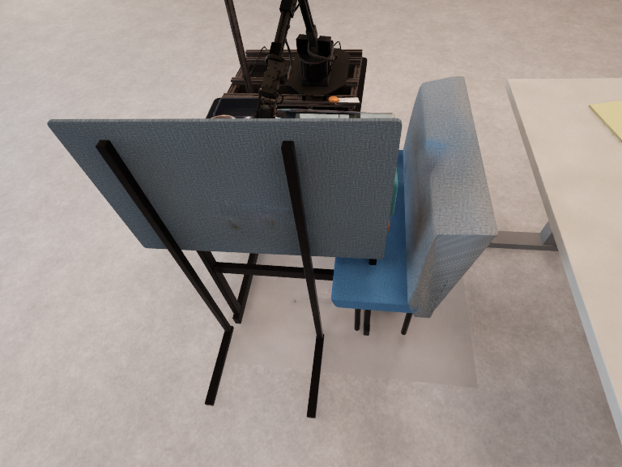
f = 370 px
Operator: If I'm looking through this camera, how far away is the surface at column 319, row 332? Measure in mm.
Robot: 1361 millimeters, roughly.
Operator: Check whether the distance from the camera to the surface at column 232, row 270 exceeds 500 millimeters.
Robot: Yes.
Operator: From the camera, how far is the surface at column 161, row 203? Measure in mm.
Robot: Maybe 869 millimeters.
